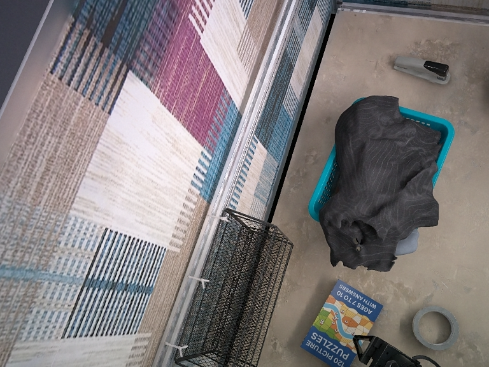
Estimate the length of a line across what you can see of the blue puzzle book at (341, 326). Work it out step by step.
True span ≈ 19.4 cm
Edges: (322, 360), (361, 292)
Span in pixels = √((361 − 322)² + (360 − 292)²) = 78 px
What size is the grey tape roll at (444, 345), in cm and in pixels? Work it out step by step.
True span ≈ 9.9 cm
Edges: (435, 305), (435, 349)
Span in pixels = 349 − 305 = 44 px
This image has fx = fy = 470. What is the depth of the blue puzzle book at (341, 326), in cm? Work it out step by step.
Distance from the camera = focal length × true span ÷ span in pixels = 470 × 19.4 ÷ 78 = 116.9 cm
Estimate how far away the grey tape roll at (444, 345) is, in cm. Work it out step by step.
Distance from the camera = focal length × true span ÷ span in pixels = 470 × 9.9 ÷ 44 = 105.8 cm
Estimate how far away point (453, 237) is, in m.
1.182
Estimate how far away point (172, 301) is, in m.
0.944
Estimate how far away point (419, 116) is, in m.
1.181
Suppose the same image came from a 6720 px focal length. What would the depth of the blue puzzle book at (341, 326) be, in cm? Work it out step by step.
Distance from the camera = focal length × true span ÷ span in pixels = 6720 × 19.4 ÷ 78 = 1671.4 cm
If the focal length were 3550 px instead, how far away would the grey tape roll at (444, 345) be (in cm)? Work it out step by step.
Distance from the camera = focal length × true span ÷ span in pixels = 3550 × 9.9 ÷ 44 = 798.8 cm
